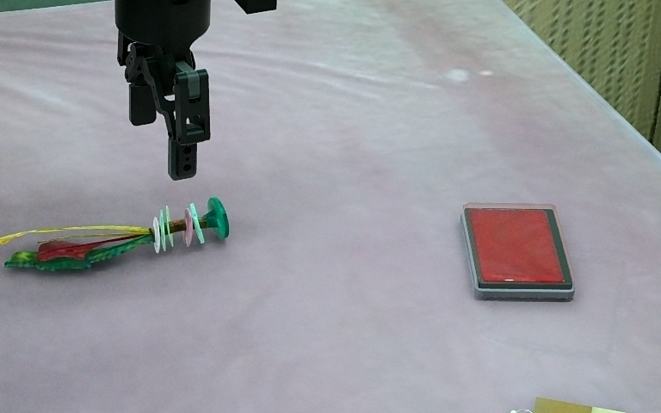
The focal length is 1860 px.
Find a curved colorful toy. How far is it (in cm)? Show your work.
Location: (59, 249)
Edge pixels: (9, 258), (227, 218)
Size in the image = sqrt((227 - 9)^2 + (258 - 218)^2) = 222 px
Real size ≈ 18.9 cm
Distance from the camera = focal length * real size / size in the image = 1860 * 18.9 / 222 = 158.4 cm
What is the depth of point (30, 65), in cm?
187.5
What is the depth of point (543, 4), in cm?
253.2
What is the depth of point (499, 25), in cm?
200.0
